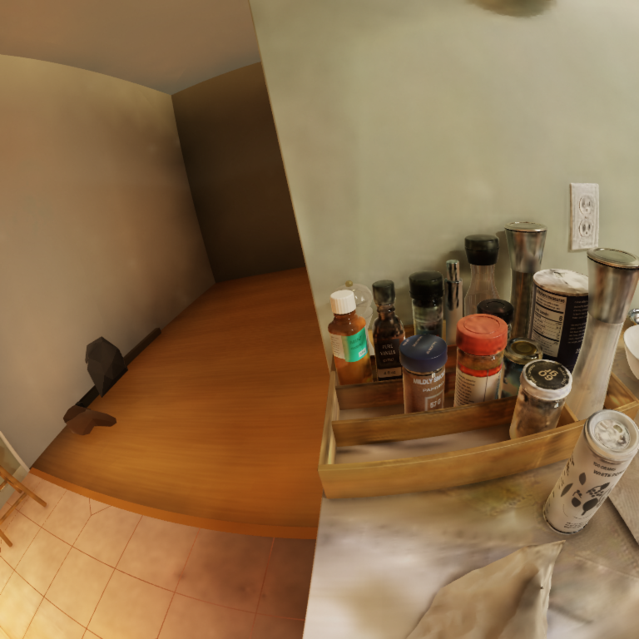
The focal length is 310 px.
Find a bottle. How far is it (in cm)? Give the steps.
Position in the image: (344, 344)
Endpoints: (330, 339), (366, 334)
Size in the image = sqrt((366 - 330)^2 + (339 - 334)^2) = 36 px
Physical size ≈ 4.5 cm
Depth = focal length * physical size / size in the image = 310 * 4.5 / 36 = 38.8 cm
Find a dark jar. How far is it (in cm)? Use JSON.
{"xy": [423, 284], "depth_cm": 38.5}
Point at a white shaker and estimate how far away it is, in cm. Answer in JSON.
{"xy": [599, 452], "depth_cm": 13.5}
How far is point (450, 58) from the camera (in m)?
0.299
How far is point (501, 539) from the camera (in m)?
0.191
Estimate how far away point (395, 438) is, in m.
0.320
